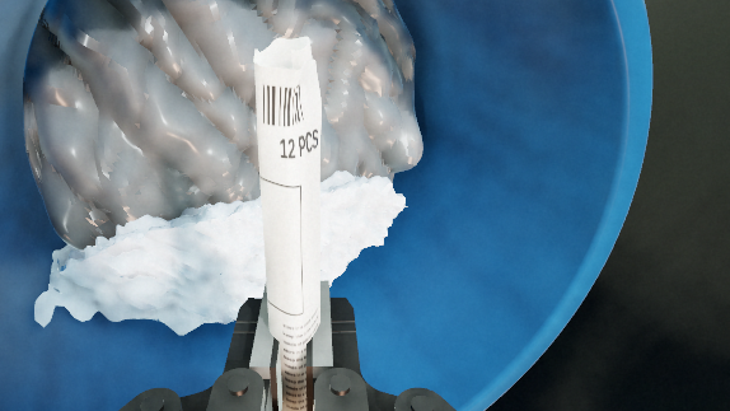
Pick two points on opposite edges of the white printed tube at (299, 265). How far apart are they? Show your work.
Physical size ≈ 1.4 cm
Edge pixels: (266, 267), (320, 265)
Size in the image = √((320 − 266)² + (267 − 265)²) = 54 px
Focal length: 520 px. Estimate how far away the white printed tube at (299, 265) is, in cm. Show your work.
Distance from the camera = focal length × physical size ÷ size in the image = 520 × 1.4 ÷ 54 = 13.5 cm
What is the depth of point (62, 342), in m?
0.253
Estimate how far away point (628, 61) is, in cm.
20.3
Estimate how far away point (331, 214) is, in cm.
31.3
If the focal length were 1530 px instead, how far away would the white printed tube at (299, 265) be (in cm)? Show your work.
Distance from the camera = focal length × physical size ÷ size in the image = 1530 × 1.4 ÷ 54 = 39.7 cm
